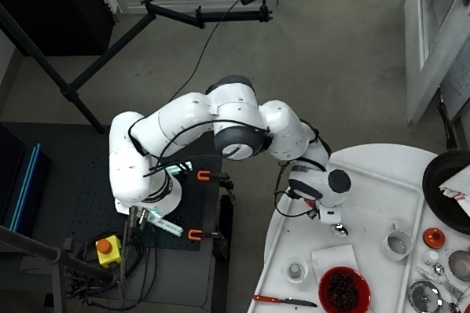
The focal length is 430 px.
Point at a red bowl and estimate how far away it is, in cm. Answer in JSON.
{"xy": [362, 298], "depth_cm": 136.5}
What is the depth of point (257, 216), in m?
2.29
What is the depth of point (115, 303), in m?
2.15
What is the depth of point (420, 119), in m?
2.49
